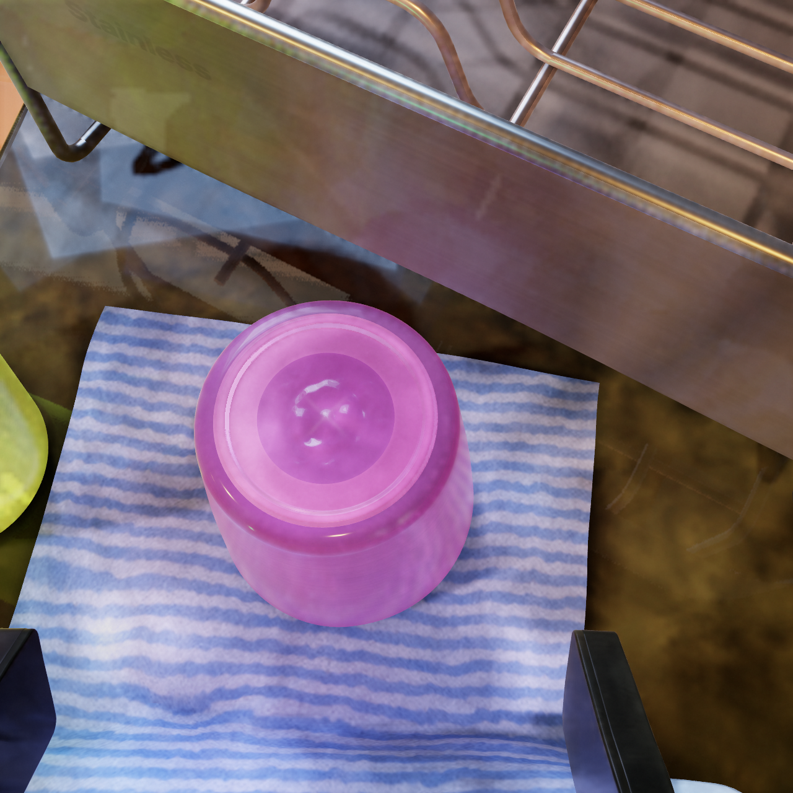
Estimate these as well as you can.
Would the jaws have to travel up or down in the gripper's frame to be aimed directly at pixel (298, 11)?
up
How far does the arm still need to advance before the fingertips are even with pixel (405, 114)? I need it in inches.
2
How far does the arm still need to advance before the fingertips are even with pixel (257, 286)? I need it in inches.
6
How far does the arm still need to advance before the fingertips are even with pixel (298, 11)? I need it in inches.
8
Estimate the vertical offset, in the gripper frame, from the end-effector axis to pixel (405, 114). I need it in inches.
up by 3
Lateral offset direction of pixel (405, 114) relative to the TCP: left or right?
right
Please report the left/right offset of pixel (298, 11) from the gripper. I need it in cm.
left by 2
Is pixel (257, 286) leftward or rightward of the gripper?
left
